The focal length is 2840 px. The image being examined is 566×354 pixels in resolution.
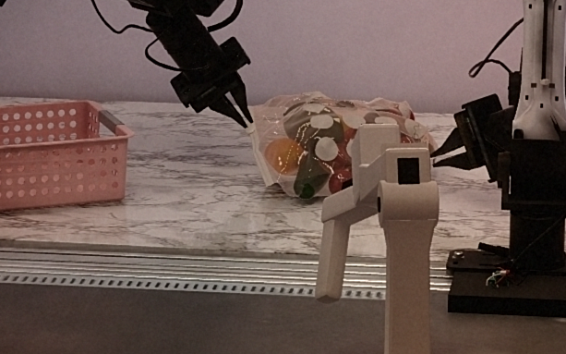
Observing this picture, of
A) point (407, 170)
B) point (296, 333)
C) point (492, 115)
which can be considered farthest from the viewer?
point (492, 115)

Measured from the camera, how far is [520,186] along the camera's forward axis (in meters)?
3.18

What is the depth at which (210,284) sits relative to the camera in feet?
10.52

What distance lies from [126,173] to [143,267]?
41.1 centimetres

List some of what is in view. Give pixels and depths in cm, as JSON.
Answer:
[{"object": "pink plastic basket", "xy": [32, 171], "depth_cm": 346.7}]

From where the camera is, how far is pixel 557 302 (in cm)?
308.6

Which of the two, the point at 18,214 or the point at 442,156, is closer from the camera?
the point at 18,214

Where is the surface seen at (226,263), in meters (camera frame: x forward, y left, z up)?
(3.273, 0.065, -0.100)

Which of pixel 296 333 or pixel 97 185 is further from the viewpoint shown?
pixel 97 185

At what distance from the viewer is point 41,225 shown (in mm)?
3422

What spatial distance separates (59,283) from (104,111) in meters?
0.46

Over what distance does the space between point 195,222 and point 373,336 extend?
18.59 inches

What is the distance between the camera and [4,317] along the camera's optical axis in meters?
3.09

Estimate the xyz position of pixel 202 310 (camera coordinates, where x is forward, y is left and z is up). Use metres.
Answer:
(3.113, 0.088, -0.146)

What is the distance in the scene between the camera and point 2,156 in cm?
344.8

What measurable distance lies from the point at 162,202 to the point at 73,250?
0.23 meters

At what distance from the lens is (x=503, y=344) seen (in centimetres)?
300.2

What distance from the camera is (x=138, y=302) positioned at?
3138mm
